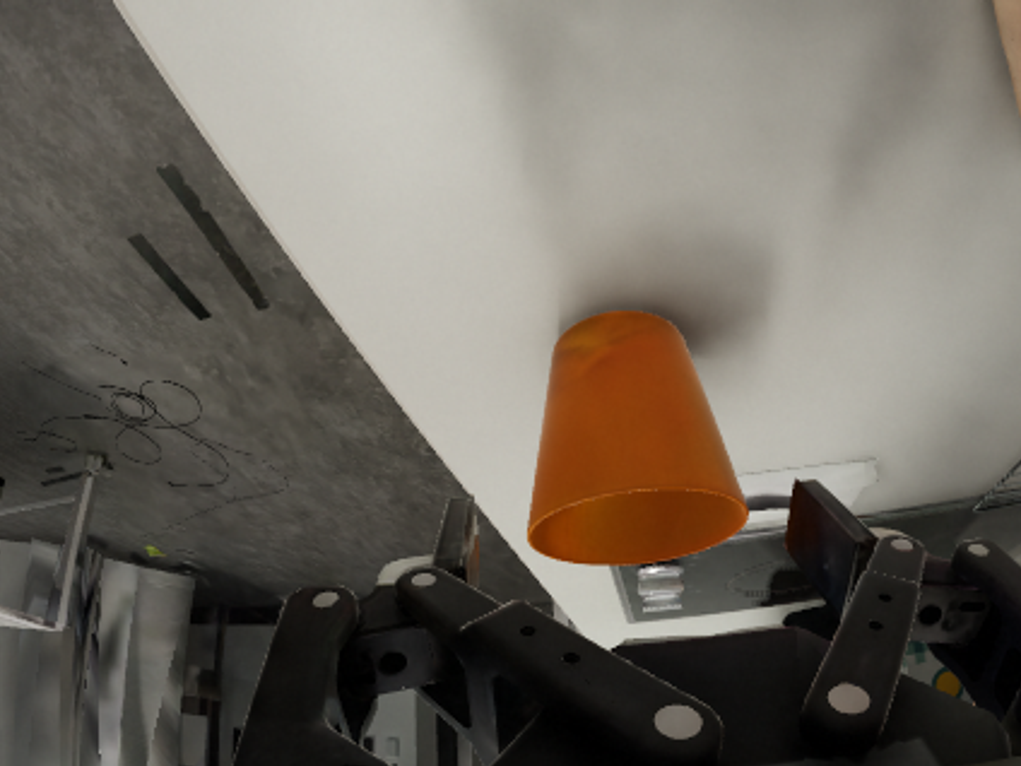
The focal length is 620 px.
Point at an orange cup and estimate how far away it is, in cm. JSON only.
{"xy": [622, 480], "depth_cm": 18.4}
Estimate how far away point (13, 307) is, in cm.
128.9
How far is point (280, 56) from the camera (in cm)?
12.5
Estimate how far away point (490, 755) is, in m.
0.100
